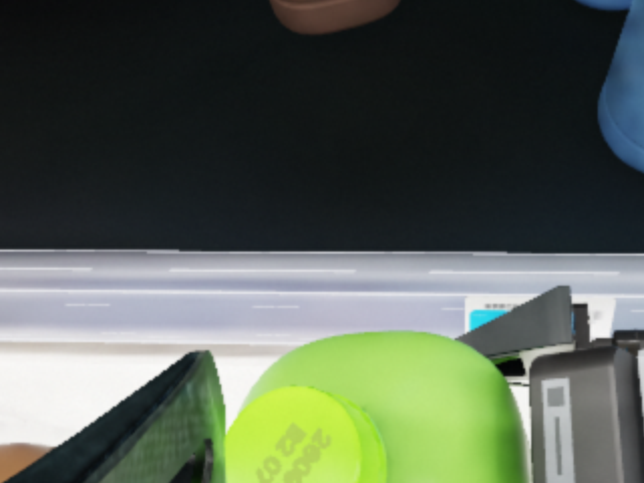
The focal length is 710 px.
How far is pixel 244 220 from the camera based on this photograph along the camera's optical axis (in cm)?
43.1

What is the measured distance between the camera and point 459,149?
421 millimetres

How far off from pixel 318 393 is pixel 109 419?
0.222 feet

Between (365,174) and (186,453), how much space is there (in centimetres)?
34.4

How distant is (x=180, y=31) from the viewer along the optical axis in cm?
48.8

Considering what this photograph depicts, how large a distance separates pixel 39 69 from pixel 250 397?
362 mm

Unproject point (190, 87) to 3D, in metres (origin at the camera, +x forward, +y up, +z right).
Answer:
(0.471, 0.100, -0.083)

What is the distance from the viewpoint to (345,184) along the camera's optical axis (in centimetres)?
42.7

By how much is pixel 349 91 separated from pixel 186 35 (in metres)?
0.121

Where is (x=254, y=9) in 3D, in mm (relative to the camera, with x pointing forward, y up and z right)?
(484, 157, -44)

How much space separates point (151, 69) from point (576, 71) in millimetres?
274

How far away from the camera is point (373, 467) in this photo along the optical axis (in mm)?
148

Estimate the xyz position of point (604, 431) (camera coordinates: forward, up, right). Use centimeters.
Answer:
(15.8, -4.3, 6.4)

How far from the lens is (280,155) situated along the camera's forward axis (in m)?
0.441

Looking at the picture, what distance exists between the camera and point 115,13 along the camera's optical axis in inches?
19.80

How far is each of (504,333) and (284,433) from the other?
12.1cm

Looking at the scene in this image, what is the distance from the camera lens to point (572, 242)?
388 millimetres

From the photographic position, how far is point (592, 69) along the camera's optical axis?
0.423m
